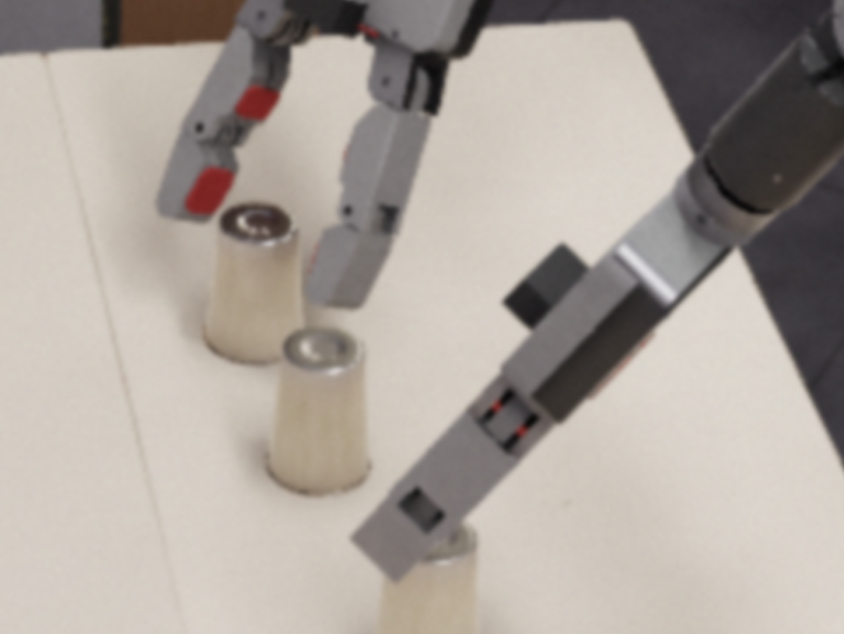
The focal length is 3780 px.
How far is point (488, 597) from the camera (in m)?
2.08
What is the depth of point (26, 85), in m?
2.47
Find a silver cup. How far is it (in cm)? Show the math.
Position in the image: (313, 366)
Edge pixels: (318, 326), (318, 496)
Apparent span = 496 - 326 = 170 px
True span ~ 9.7 cm
Depth = focal length * true span / apparent span = 3780 * 9.7 / 170 = 215.7 cm
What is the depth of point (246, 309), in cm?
222.1
